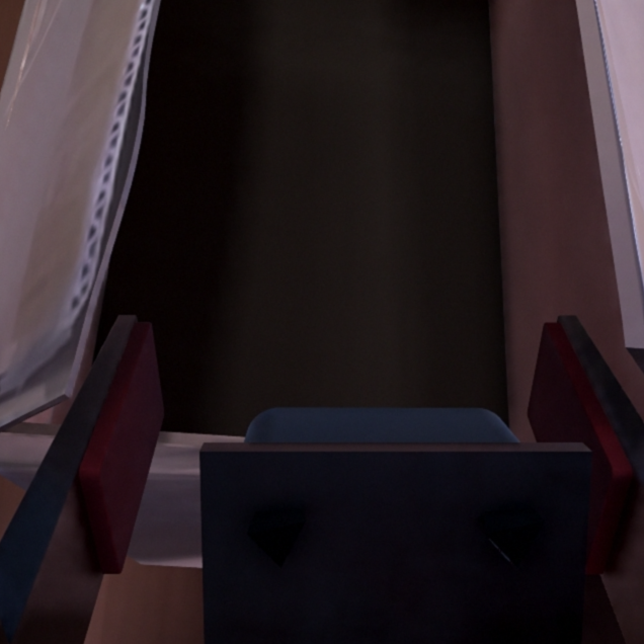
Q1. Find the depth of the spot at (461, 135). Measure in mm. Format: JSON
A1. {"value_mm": 345}

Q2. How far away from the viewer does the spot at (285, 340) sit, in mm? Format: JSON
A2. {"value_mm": 300}

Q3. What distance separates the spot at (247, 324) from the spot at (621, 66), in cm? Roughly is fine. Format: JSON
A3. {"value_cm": 18}

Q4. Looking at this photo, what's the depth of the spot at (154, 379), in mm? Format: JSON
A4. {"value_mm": 149}

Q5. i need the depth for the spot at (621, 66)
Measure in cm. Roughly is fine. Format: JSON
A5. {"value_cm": 15}

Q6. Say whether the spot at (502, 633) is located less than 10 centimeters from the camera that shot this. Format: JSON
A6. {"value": true}

